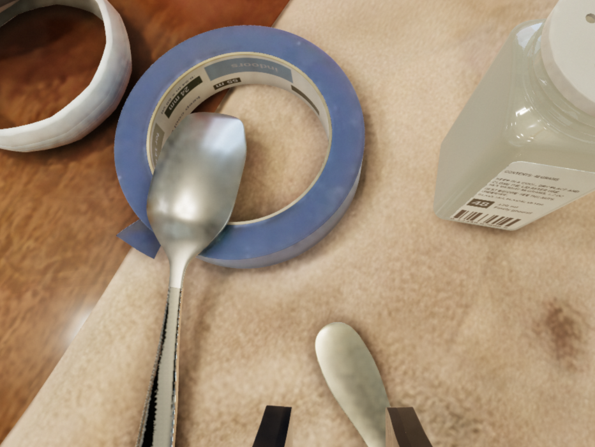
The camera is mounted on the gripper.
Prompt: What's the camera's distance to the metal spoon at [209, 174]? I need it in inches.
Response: 6.7 in

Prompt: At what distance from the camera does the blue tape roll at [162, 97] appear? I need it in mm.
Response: 191 mm

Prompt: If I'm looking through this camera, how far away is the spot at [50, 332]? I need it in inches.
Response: 7.7 in

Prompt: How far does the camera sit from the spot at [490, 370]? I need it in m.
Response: 0.177 m

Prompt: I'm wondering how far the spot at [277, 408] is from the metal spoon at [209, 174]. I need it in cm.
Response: 9.4 cm

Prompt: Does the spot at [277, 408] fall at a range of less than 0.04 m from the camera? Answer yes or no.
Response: no

